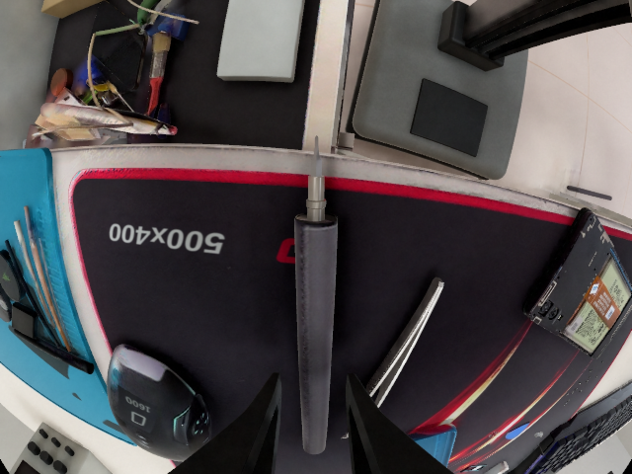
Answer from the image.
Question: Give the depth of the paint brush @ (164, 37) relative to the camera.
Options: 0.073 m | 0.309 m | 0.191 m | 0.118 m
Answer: 0.191 m

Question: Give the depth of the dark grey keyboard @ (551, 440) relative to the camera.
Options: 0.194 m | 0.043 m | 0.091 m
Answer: 0.194 m

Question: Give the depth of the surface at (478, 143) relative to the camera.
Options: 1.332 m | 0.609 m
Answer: 0.609 m

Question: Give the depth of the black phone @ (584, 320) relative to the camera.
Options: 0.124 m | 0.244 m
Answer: 0.124 m

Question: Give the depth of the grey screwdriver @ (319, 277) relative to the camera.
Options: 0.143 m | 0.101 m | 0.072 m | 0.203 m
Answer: 0.101 m

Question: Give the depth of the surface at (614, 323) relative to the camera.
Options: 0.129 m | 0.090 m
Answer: 0.129 m

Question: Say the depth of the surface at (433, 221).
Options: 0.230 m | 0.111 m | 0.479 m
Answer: 0.111 m

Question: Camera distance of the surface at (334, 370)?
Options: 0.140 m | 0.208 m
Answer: 0.140 m

